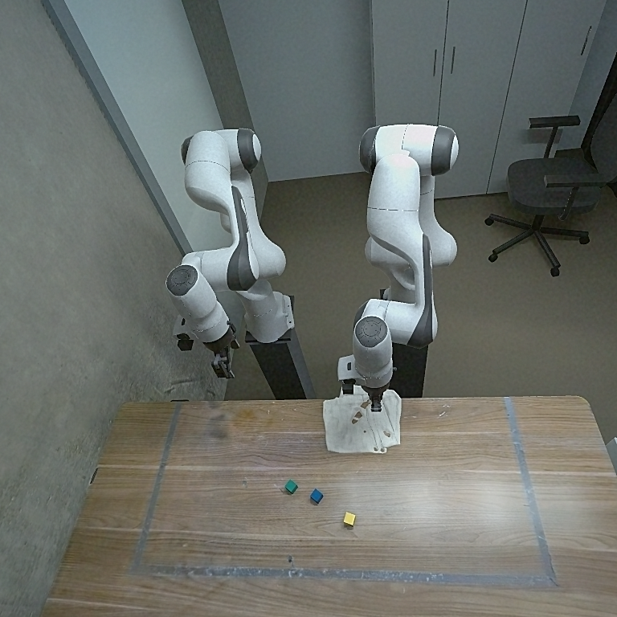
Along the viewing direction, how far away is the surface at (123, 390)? 1.44 m
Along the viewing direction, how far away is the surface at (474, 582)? 0.95 m
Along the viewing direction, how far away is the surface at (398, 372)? 1.59 m
